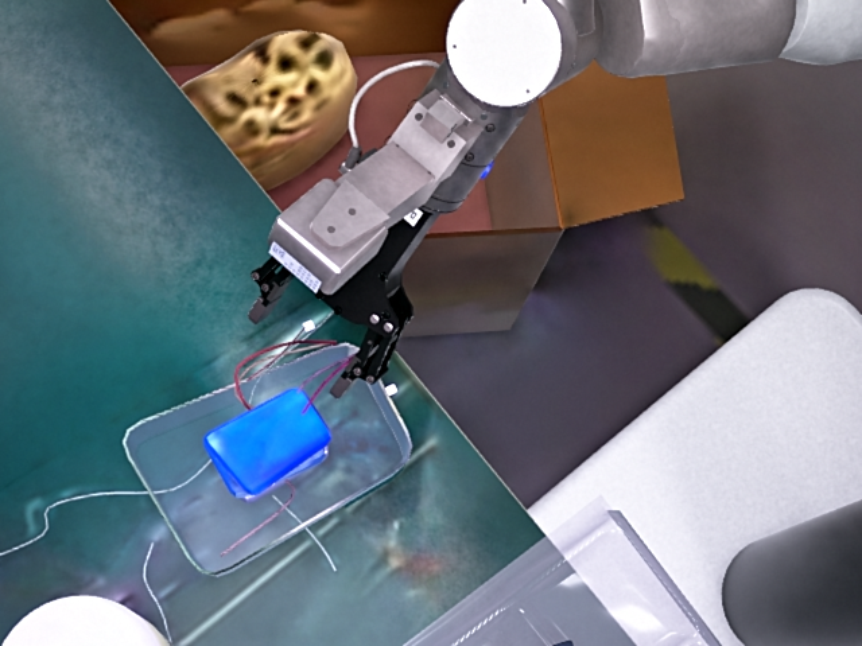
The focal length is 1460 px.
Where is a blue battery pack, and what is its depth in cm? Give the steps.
Position in the image: (264, 432)
Edge pixels: (225, 469), (316, 408)
Apparent size = √((316 - 225)² + (469 - 408)²) = 110 px
Real size ≈ 7.4 cm
Depth = focal length × real size / apparent size = 1460 × 7.4 / 110 = 98.2 cm
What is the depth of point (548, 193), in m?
1.51
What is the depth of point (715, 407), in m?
1.57
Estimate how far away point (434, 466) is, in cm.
105.6
